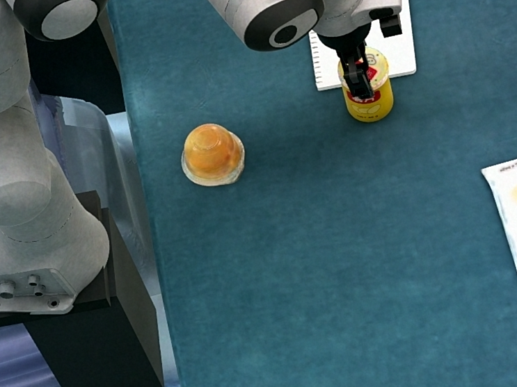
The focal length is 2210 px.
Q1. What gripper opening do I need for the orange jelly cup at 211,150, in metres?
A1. approximately 0.09 m

